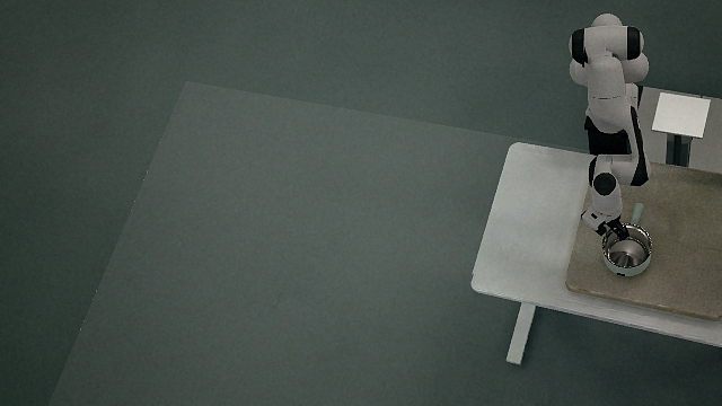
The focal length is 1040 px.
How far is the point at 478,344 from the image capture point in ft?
14.368

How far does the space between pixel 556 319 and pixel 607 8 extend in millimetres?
1554

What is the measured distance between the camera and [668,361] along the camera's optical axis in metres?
4.165

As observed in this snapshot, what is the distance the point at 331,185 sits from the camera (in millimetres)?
4868

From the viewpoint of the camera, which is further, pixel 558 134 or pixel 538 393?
pixel 558 134

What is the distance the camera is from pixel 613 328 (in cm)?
427.3

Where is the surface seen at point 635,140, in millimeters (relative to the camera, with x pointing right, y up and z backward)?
(838, 191, -3178)

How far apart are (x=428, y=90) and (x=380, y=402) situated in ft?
4.947

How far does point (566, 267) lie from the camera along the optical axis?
360.9 centimetres

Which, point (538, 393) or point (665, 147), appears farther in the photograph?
point (665, 147)

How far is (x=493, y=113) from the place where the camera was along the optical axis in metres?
4.823

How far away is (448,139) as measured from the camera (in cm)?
482.2

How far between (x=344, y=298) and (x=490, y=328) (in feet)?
2.176

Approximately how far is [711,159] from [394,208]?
4.568 feet

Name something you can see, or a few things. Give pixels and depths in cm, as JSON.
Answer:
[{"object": "green pot", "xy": [628, 250], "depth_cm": 352.5}]

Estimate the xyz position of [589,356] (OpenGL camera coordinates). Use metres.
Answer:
(0.932, -0.628, -4.247)

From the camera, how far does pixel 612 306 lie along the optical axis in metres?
3.515

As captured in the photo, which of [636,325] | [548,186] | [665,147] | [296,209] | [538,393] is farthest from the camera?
[296,209]
